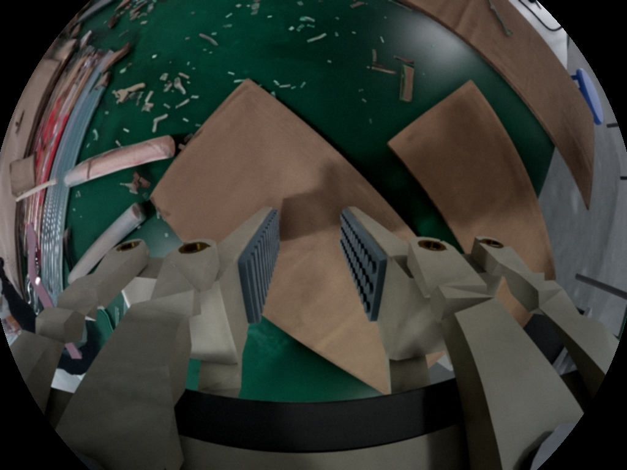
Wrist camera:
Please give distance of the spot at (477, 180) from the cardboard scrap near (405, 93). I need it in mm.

Looks like 71 millimeters.

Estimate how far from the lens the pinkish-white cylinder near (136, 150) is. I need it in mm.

The pinkish-white cylinder near (136, 150) sits about 97 millimeters away.

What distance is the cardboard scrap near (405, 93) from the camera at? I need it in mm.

Looks like 107 millimeters.

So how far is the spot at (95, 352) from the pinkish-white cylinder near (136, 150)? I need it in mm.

~182 millimeters

